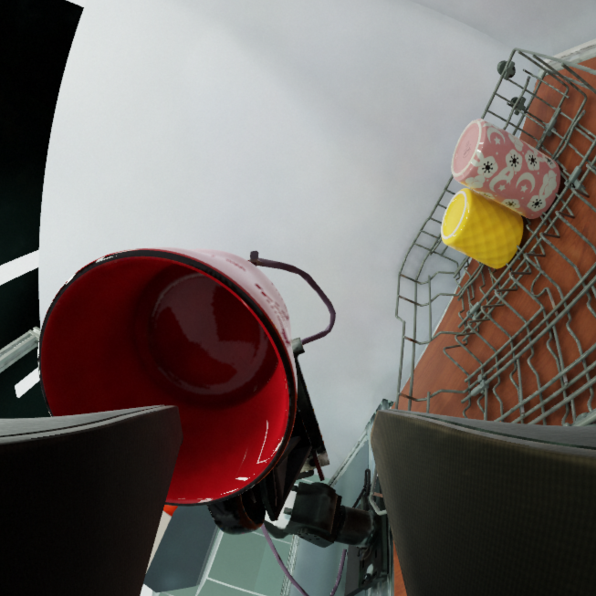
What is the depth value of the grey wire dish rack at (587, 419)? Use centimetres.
12.6 cm
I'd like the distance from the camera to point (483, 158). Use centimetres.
32.1 cm
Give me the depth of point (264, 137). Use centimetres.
57.5 cm
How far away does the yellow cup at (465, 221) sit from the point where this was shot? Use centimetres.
38.6 cm
